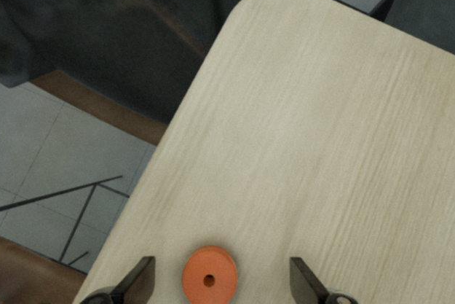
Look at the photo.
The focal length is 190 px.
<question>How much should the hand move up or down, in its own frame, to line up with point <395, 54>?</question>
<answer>156 millimetres up</answer>
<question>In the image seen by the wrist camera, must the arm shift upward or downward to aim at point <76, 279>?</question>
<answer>down</answer>
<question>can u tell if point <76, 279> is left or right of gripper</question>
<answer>left</answer>
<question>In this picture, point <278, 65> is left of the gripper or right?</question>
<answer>right</answer>
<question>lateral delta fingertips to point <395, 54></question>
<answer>140 millimetres to the right</answer>
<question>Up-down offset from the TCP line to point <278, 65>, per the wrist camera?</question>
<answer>146 millimetres up</answer>
